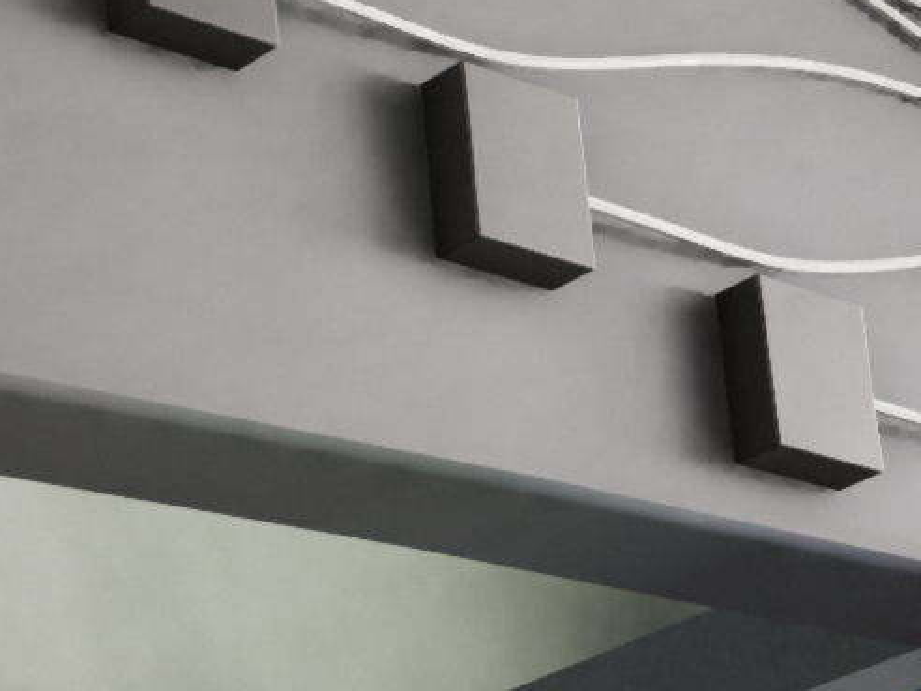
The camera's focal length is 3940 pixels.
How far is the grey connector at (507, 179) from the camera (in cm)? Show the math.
Real span ≈ 3.2 cm
Opposite edges: (498, 73), (516, 280)
Apparent span = √((516 − 498)² + (280 − 73)²) = 208 px
Depth = focal length × real span ÷ apparent span = 3940 × 3.2 ÷ 208 = 60.6 cm
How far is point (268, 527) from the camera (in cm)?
163.9
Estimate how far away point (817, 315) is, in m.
0.630
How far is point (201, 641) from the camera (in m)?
1.593
